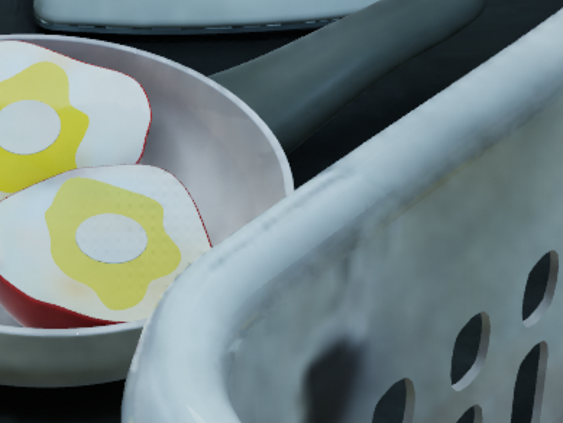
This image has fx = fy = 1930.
**Question:** How far apart, point to point, are the point at (245, 303) and the point at (358, 260)?
A) 84 mm B) 29 mm C) 59 mm D) 41 mm
**Answer:** B

**Question:** Who is nearer to the camera, the point at (411, 335) or the point at (77, 151)?
A) the point at (411, 335) B) the point at (77, 151)
**Answer:** A

**Question:** Need to know the nearer one: the point at (303, 74) or the point at (358, 260).
A) the point at (358, 260) B) the point at (303, 74)
**Answer:** A

**Question:** When you look at this picture and think about how far things are from the camera, which would you say is nearer, the point at (235, 7) or the point at (245, 303)?
A) the point at (235, 7) B) the point at (245, 303)
**Answer:** B

**Question:** Give an estimate of the distance between the point at (362, 34) and the point at (411, 335).
A) 103 mm B) 35 mm C) 60 mm D) 175 mm
**Answer:** D

**Question:** How far does the point at (362, 34) lie from the point of view of this shot?
A) 160 mm B) 234 mm C) 342 mm D) 499 mm
**Answer:** D

